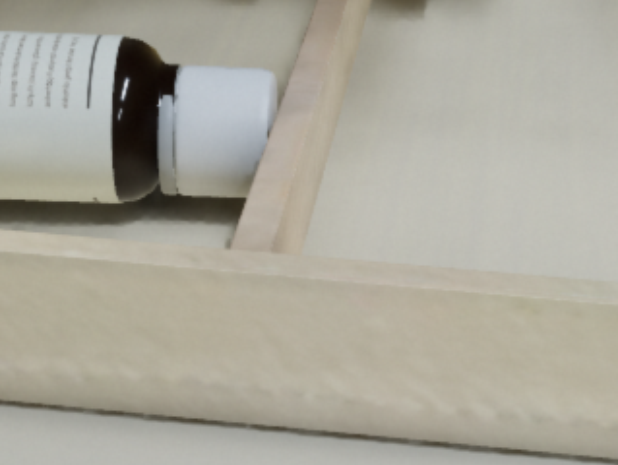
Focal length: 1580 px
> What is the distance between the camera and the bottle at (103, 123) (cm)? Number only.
25.0
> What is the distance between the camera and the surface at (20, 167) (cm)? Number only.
25.3
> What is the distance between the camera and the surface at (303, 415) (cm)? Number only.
21.9
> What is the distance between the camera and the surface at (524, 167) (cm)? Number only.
28.5
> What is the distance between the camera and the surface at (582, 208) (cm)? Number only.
27.2
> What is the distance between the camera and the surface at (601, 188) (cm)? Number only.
27.9
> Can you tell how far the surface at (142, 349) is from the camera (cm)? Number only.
21.7
